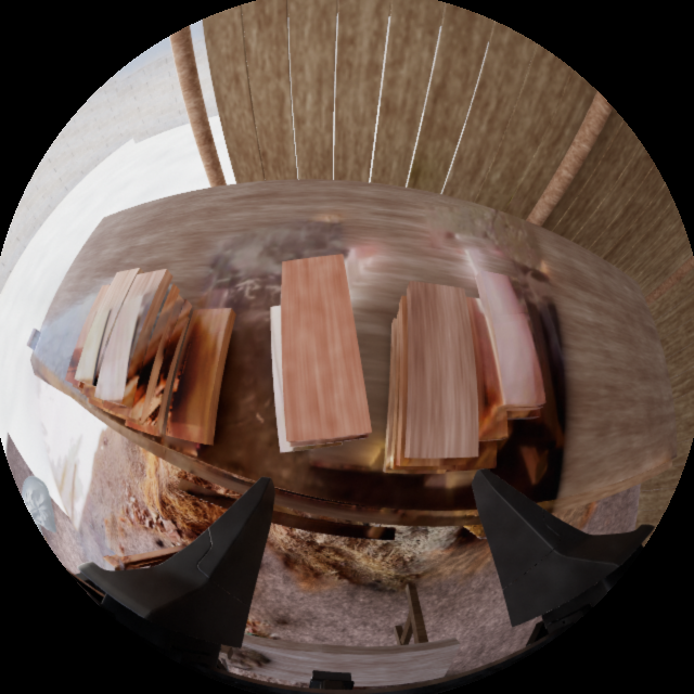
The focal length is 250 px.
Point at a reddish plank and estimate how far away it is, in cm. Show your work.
Location: (309, 296)
Edges: (282, 352), (357, 343)
Apparent span = sqrt((357 - 282)**2 + (352 - 343)**2) = 76 px
True span ~ 7.1 cm
Distance from the camera = focal length * true span / apparent span = 250 * 7.1 / 76 = 23.4 cm
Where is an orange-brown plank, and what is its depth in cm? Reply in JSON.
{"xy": [193, 369], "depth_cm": 30.1}
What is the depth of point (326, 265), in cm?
26.9
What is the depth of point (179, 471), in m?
0.663
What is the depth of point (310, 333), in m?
0.233
